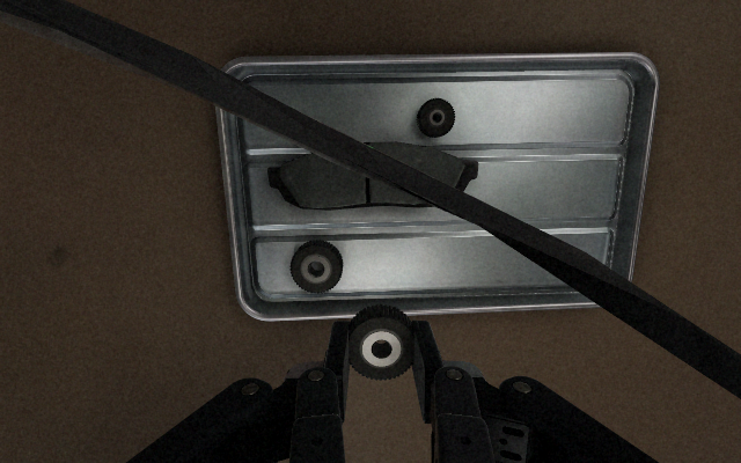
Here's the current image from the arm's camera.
The physical width of the small black gear near (430, 123) comes out to 21 millimetres.
The depth of the black gear near (389, 321) is 141 millimetres.
The depth at the small black gear near (430, 123) is 190 millimetres.
